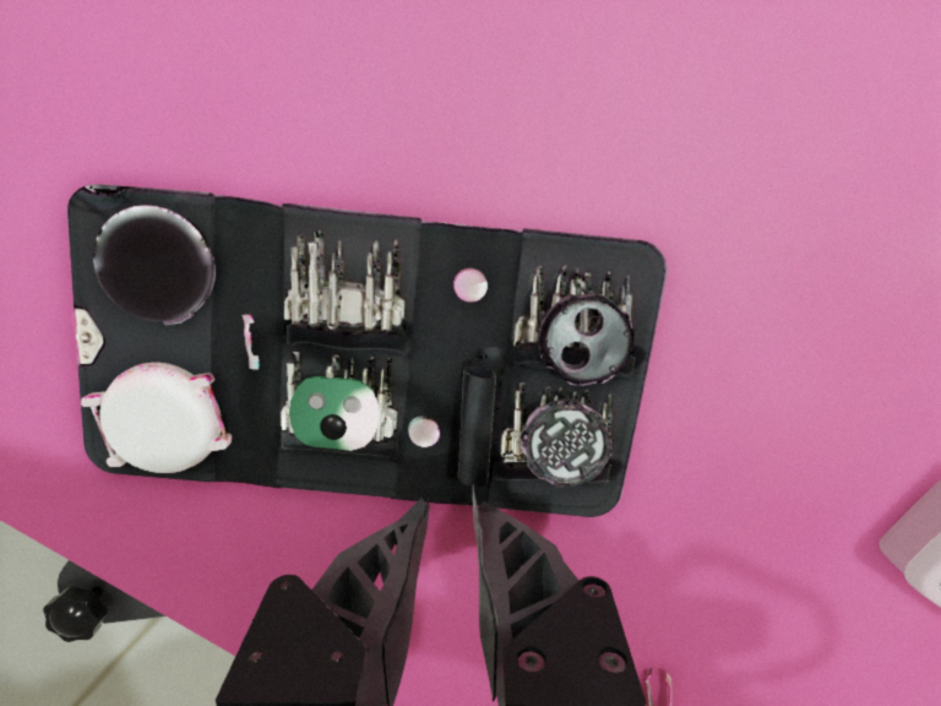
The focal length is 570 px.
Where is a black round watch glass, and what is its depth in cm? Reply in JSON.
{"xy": [140, 256], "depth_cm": 19.5}
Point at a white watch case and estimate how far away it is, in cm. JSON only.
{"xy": [147, 430], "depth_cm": 20.6}
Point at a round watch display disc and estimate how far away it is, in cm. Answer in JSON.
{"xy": [548, 447], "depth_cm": 21.1}
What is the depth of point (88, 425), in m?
0.21
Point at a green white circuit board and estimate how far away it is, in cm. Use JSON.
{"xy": [324, 407], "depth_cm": 20.5}
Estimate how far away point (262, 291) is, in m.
0.20
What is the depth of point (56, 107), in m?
0.19
